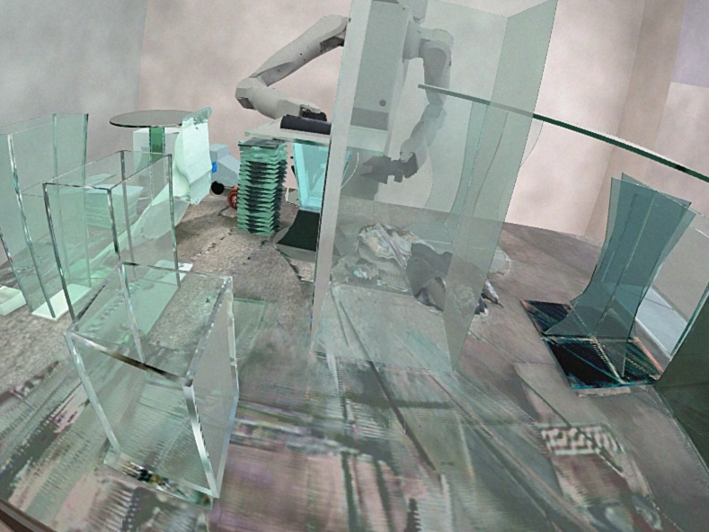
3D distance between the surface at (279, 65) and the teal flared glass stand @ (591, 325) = 136.7cm
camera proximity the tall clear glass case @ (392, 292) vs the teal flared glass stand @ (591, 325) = the tall clear glass case
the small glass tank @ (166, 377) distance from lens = 28.0cm
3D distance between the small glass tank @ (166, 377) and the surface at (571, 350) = 73.0cm
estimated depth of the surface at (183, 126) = 73.0cm
